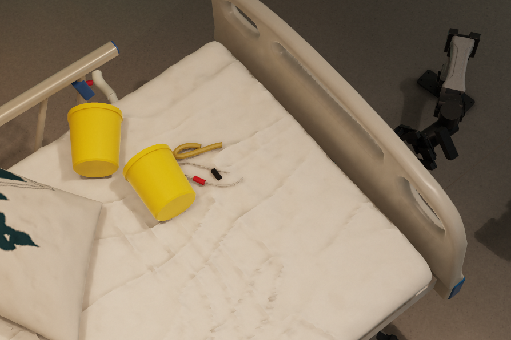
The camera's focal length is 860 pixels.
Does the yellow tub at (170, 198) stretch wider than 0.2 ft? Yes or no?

Yes

